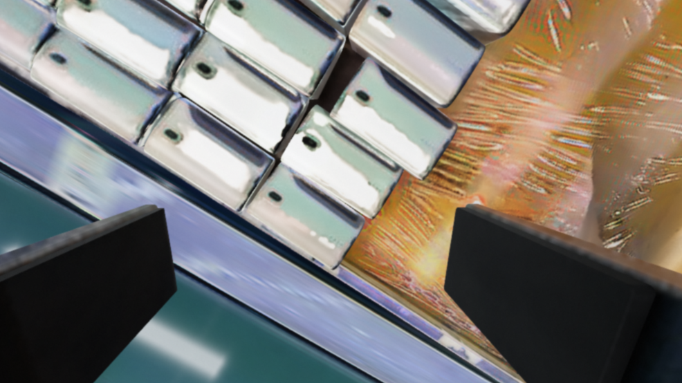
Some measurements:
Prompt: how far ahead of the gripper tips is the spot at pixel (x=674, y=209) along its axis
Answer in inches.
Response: 4.2 in

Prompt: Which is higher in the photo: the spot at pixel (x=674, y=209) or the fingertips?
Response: the spot at pixel (x=674, y=209)

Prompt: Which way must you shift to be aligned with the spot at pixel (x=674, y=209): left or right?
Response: right

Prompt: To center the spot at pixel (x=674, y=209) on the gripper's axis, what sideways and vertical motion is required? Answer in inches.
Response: right by 9.6 in / down by 0.4 in

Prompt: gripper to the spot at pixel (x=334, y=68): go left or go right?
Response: right

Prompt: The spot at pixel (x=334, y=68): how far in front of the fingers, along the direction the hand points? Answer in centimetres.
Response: 11.9 cm

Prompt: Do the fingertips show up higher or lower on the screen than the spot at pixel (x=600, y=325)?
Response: higher

